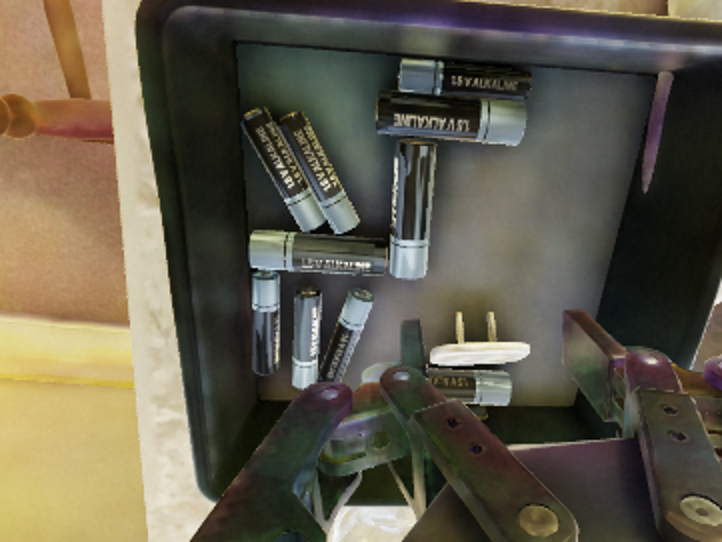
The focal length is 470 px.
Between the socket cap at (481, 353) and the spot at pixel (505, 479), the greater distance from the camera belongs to the socket cap at (481, 353).
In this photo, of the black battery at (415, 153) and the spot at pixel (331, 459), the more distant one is the black battery at (415, 153).
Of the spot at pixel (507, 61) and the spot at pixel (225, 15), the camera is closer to the spot at pixel (225, 15).
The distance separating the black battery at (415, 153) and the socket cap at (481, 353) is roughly 7.7 centimeters.
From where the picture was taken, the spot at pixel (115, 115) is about 17.7 centimeters away.
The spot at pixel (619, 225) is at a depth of 17.7 centimeters.
